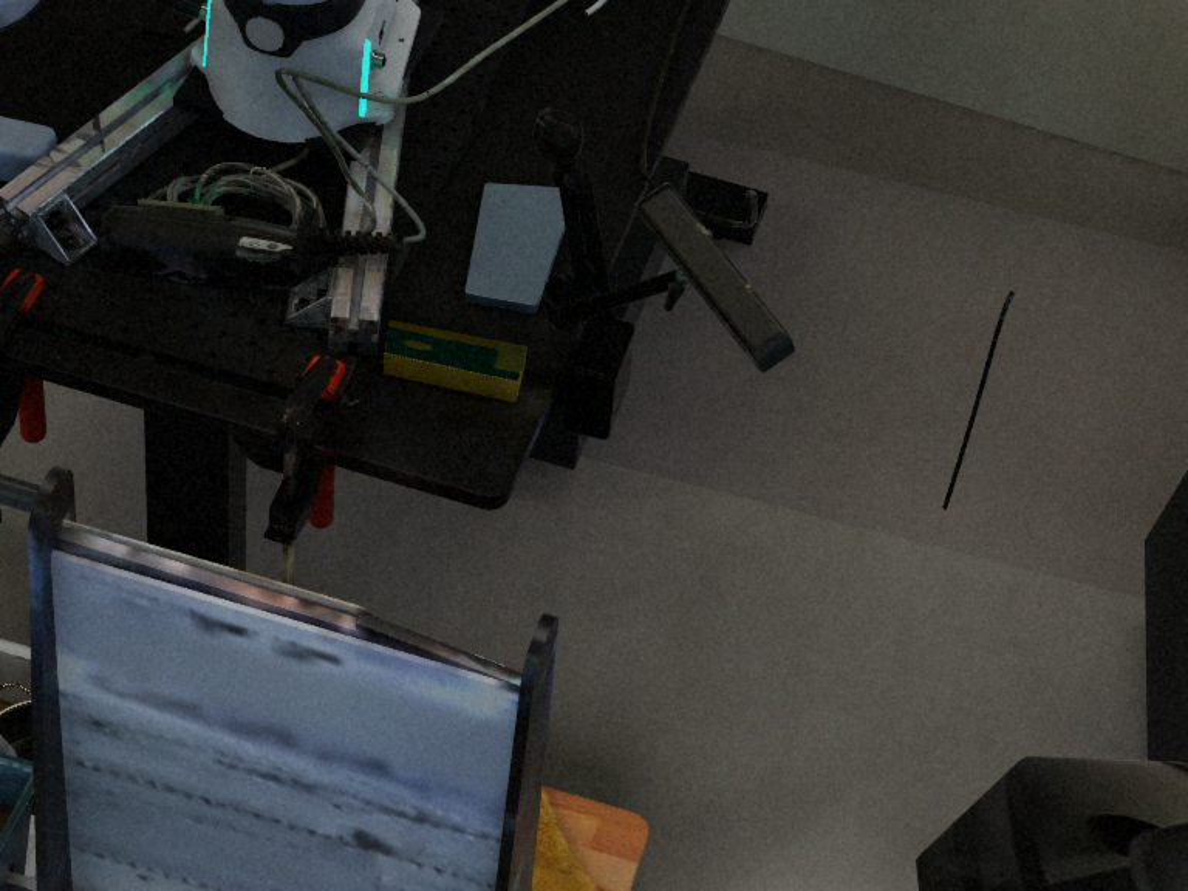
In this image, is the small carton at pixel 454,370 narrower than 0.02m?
nope
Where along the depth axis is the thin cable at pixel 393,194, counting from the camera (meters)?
Around 2.74m.
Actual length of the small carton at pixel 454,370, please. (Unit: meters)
It's about 0.12m long.
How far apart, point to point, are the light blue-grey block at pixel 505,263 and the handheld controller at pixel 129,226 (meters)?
Just about 0.32m.
